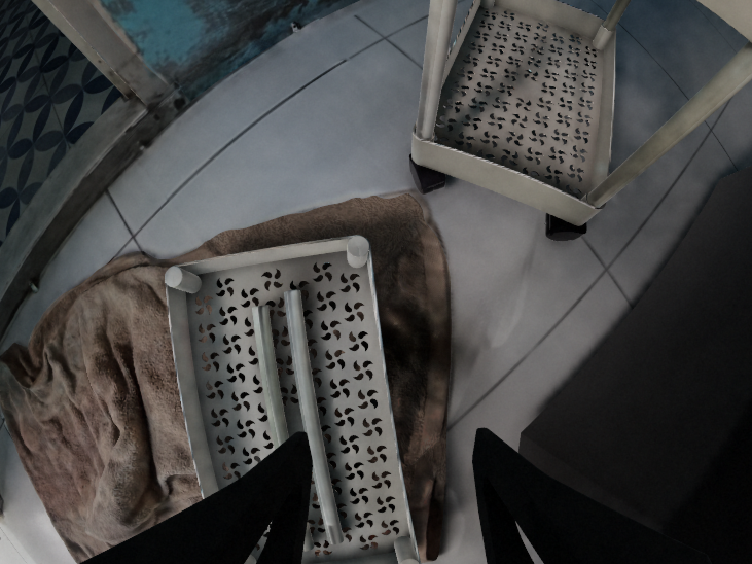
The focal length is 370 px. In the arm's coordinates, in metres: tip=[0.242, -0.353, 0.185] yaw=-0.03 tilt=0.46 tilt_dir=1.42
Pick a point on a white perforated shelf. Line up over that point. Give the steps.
White perforated shelf: pixel (184, 338)
Going straight down, the gripper lands at: (377, 366)
Offset right in the image ≈ -0.183 m
Offset up in the image ≈ 0.029 m
Image right, in the arm's axes = (cos(yaw), sin(yaw)) = (cos(-0.03), sin(-0.03)) = (1.000, -0.030)
Image up, in the arm's axes = (-sin(yaw), cos(yaw)) = (0.030, 1.000)
Move = offset right × image right + offset up × image up = -0.183 × (1.000, -0.030) + 0.029 × (0.030, 1.000) = (-0.182, 0.034) m
Goal = tip + move = (0.242, -0.353) + (-0.182, 0.034) = (0.060, -0.319) m
Distance to move = √((-0.182)² + 0.034²) = 0.185 m
Lined up already (within 0.02 m)? 0.185 ≥ 0.02, so no
